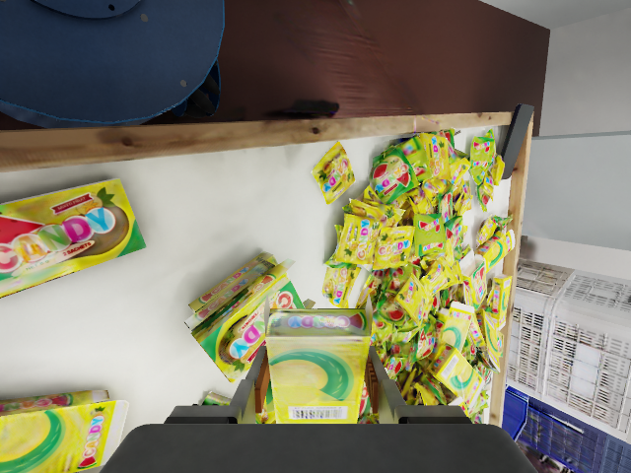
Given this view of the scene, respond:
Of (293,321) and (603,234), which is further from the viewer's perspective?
(603,234)

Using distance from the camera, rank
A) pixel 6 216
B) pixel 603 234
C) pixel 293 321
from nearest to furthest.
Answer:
1. pixel 293 321
2. pixel 6 216
3. pixel 603 234

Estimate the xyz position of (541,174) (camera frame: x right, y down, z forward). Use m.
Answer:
(1.129, -0.308, 1.564)

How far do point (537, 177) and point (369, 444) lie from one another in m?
1.882

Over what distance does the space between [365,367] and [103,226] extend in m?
0.205

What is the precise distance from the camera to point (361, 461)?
9.4 centimetres

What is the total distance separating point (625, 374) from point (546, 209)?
769mm

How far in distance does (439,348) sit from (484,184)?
32.1 centimetres

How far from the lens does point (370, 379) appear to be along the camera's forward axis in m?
0.163

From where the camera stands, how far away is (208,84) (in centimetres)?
71.4

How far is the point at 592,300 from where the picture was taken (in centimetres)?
131.8

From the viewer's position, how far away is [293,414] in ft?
0.680

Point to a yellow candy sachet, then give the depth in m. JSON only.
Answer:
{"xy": [338, 279], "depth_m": 0.413}

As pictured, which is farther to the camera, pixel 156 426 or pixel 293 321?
pixel 293 321

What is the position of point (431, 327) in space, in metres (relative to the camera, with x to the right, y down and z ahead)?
(0.197, 0.155, 0.534)

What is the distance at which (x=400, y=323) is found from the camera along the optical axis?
17.38 inches

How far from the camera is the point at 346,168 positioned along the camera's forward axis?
1.270ft

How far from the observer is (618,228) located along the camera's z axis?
4.566ft
